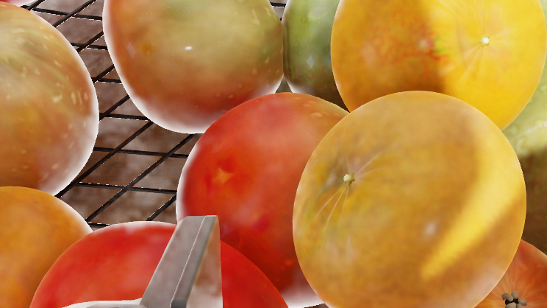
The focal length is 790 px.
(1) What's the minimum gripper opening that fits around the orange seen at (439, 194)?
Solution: 2.0 in.
